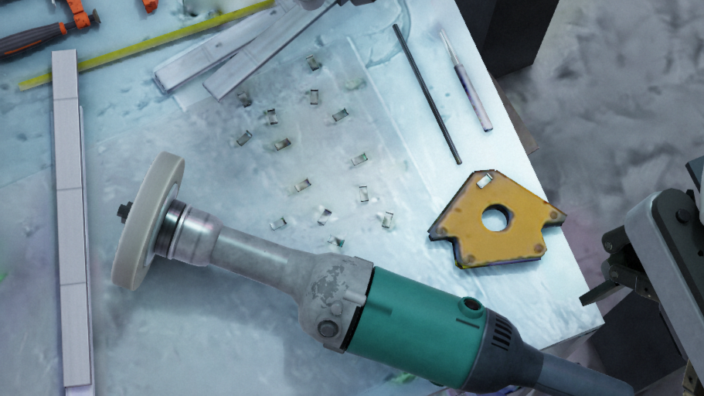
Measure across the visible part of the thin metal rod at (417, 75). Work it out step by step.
Actual size ≈ 17.5 cm
Opposite edges: (393, 24), (460, 164)
Apparent size = √((460 - 393)² + (164 - 24)²) = 155 px
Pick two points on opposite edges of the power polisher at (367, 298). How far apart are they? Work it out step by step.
Actual size ≈ 52.2 cm
Opposite edges: (118, 210), (633, 392)
Apparent size = √((633 - 118)² + (392 - 210)²) = 546 px
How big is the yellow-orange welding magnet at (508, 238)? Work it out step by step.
Actual size ≈ 11.0 cm
Opposite edges: (450, 201), (540, 259)
Apparent size = √((540 - 450)² + (259 - 201)²) = 107 px
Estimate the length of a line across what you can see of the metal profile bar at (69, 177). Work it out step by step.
Actual size ≈ 35.3 cm
Opposite edges: (65, 50), (77, 386)
Apparent size = √((77 - 65)² + (386 - 50)²) = 336 px
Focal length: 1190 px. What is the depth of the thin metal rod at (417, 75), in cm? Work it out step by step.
Distance from the camera = focal length × actual size / apparent size = 1190 × 17.5 / 155 = 134.4 cm
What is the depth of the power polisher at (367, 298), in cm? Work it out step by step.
Distance from the camera = focal length × actual size / apparent size = 1190 × 52.2 / 546 = 113.8 cm
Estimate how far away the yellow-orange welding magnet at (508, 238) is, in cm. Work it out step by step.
Distance from the camera = focal length × actual size / apparent size = 1190 × 11.0 / 107 = 122.3 cm
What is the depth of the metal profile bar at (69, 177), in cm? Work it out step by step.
Distance from the camera = focal length × actual size / apparent size = 1190 × 35.3 / 336 = 125.0 cm
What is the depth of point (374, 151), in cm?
126.6
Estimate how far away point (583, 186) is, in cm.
217.0
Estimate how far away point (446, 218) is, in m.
1.229
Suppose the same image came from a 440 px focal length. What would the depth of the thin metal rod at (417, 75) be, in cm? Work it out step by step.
Distance from the camera = focal length × actual size / apparent size = 440 × 17.5 / 155 = 49.7 cm
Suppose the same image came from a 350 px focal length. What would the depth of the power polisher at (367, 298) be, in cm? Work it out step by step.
Distance from the camera = focal length × actual size / apparent size = 350 × 52.2 / 546 = 33.5 cm
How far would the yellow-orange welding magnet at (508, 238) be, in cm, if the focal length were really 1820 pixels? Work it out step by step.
Distance from the camera = focal length × actual size / apparent size = 1820 × 11.0 / 107 = 187.1 cm
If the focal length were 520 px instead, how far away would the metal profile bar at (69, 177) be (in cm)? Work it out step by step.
Distance from the camera = focal length × actual size / apparent size = 520 × 35.3 / 336 = 54.6 cm
